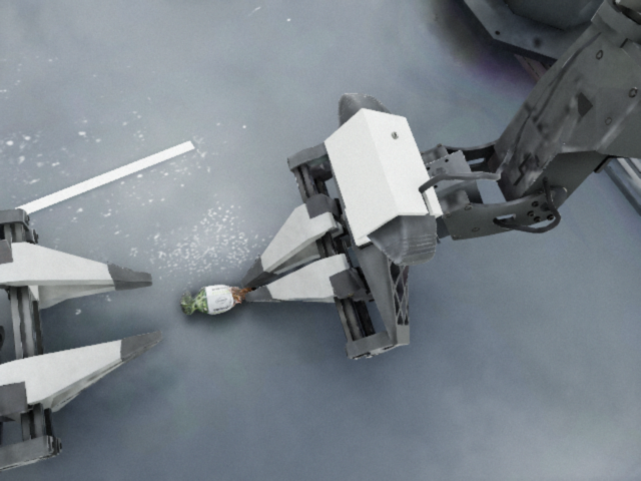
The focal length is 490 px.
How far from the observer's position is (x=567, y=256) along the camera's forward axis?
43.6 cm

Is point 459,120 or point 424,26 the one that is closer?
point 459,120

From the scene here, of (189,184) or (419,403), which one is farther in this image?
(189,184)

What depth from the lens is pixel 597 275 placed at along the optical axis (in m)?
0.43

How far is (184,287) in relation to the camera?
0.38 m

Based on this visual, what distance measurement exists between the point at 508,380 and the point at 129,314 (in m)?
0.30

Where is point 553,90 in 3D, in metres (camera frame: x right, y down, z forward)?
(0.129, -0.083, 0.268)

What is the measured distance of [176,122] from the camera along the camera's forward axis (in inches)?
16.85

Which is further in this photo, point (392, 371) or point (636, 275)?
point (636, 275)

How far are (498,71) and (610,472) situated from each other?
0.38 meters

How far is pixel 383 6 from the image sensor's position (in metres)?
0.51

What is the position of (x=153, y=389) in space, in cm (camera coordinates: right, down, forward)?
(-12.0, 10.7, 35.0)

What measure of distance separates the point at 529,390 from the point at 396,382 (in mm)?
110

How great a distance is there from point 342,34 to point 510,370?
13.89 inches

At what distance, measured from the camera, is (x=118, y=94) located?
1.410 feet

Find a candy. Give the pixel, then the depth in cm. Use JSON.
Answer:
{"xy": [208, 302], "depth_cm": 35.4}

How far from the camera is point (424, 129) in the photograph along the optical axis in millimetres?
463

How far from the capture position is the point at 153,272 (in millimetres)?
379
